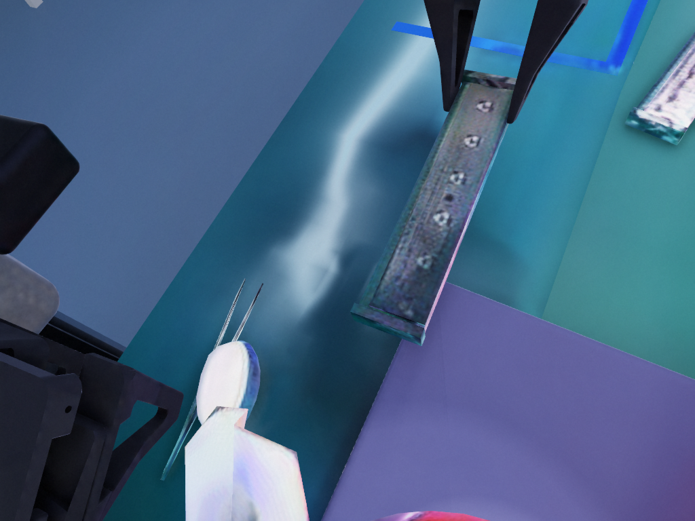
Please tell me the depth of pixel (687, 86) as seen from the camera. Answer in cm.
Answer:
37.6 cm
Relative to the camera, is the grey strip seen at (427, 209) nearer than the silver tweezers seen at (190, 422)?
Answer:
Yes
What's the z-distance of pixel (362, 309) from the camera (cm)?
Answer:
26.2 cm
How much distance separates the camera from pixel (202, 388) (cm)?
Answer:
32.2 cm
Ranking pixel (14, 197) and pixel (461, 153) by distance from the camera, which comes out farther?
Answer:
Pixel (461, 153)
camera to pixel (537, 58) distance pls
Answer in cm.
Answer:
27.2 cm
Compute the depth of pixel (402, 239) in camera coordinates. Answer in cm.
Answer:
28.0 cm
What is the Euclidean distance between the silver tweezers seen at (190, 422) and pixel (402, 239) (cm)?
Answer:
18.8 cm
